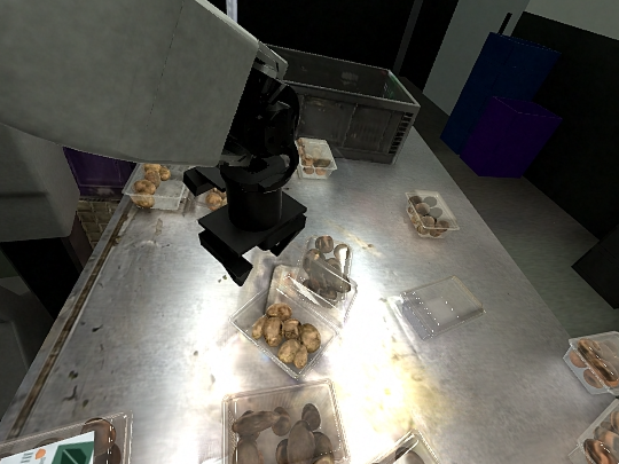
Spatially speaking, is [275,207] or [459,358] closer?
[275,207]

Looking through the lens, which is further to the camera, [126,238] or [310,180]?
[310,180]

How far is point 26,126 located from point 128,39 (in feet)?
0.19

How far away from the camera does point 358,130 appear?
1069 mm

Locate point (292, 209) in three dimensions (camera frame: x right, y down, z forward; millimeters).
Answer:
(-16, -27, 365)

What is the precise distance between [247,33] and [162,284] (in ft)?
1.78

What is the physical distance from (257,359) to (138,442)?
0.627 ft

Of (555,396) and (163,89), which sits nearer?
(163,89)

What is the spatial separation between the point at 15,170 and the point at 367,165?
0.92 meters

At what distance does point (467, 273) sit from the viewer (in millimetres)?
784

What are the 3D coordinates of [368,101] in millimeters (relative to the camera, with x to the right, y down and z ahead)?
(198, -419, 994)

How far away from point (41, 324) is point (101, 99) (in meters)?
1.11

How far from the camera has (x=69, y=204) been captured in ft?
2.41

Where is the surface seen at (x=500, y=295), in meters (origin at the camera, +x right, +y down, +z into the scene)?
(0.490, 0.160, 0.744)

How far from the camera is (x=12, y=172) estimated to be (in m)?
0.58

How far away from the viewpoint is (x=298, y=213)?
360 mm

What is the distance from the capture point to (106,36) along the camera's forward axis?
0.14 meters

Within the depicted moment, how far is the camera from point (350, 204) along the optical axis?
926 mm

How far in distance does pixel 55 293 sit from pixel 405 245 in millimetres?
917

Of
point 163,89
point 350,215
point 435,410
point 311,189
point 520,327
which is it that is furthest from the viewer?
point 311,189

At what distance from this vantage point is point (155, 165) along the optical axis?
0.83 metres

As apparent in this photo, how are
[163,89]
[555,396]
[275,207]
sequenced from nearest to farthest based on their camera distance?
[163,89]
[275,207]
[555,396]

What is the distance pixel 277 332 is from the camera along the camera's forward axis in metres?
0.54
